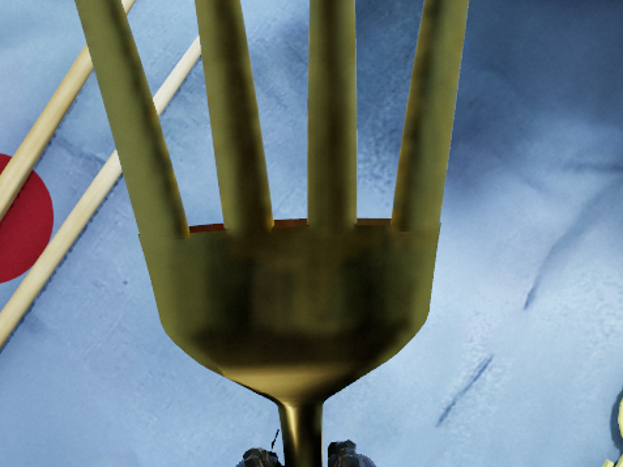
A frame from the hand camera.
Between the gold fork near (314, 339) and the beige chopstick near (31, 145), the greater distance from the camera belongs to the beige chopstick.
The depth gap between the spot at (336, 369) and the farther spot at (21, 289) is 18.6 centimeters.
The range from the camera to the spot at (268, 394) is 8.4 centimeters.
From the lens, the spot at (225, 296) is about 7.8 centimeters away.
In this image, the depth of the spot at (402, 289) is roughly 7.8 centimeters.
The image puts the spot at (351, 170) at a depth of 6.6 centimeters.
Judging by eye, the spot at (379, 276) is 7.7 centimeters from the camera.
